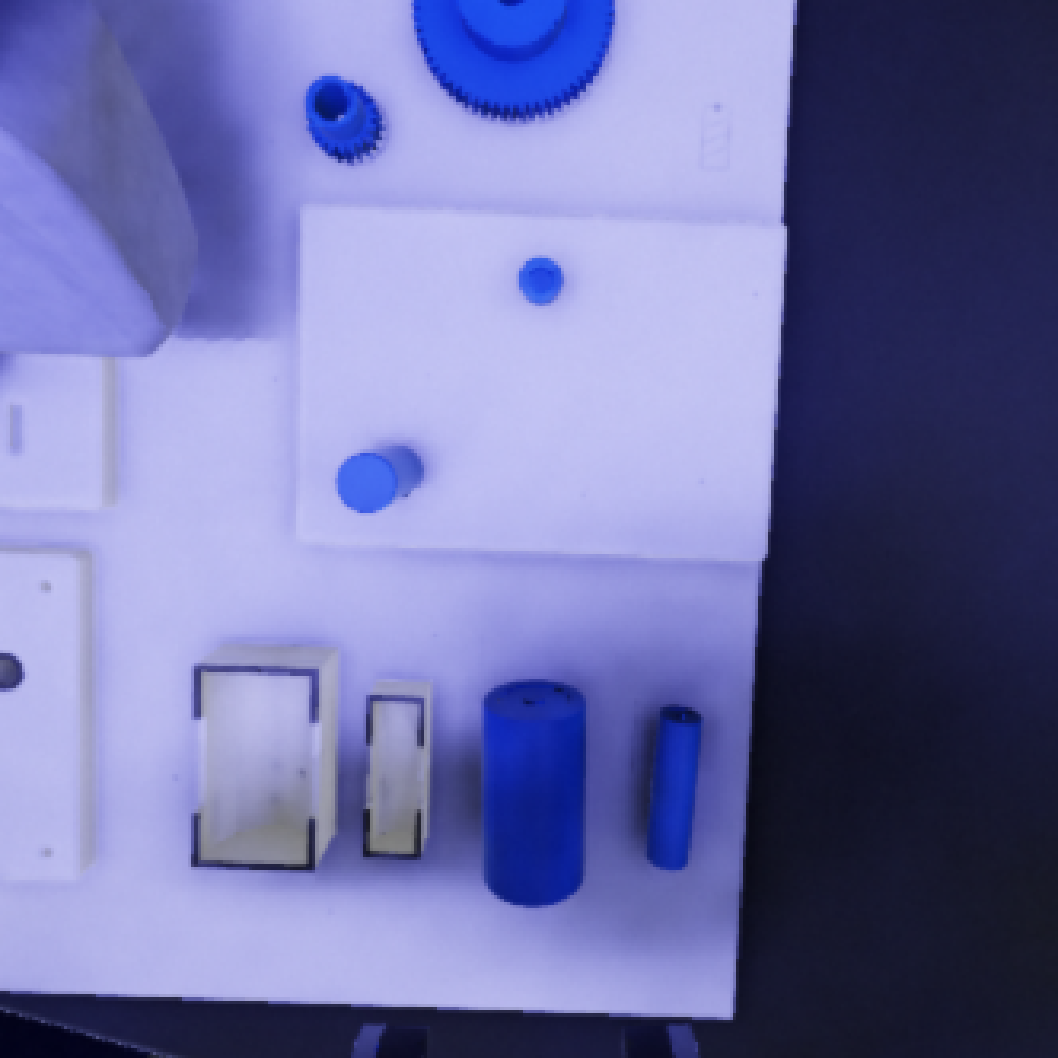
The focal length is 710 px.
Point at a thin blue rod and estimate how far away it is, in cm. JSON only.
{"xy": [664, 801], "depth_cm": 23.2}
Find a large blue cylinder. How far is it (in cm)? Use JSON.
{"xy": [517, 791], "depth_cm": 21.2}
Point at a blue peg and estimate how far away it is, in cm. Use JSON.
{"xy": [384, 466], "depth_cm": 18.8}
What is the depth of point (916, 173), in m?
0.238
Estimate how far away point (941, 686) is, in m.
0.249
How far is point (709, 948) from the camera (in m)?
0.249
